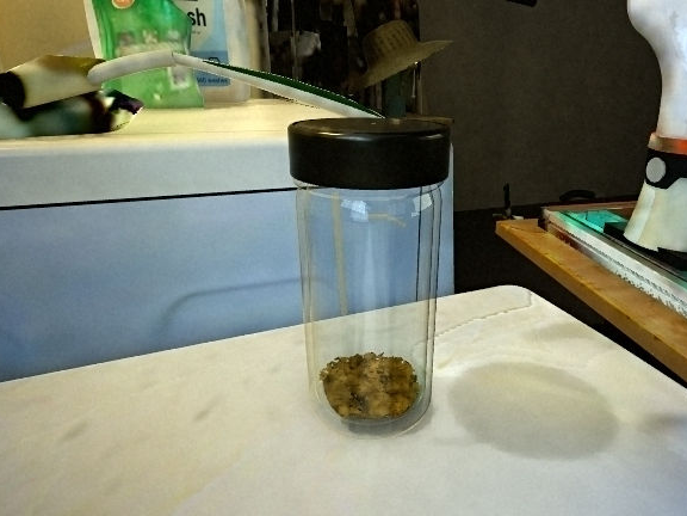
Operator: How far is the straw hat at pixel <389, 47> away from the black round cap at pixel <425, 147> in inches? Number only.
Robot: 57.0
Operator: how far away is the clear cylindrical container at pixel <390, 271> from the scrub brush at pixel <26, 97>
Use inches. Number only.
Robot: 10.5
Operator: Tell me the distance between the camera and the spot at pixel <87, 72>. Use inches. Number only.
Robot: 11.9
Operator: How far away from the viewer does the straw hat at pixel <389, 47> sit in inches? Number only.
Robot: 55.9
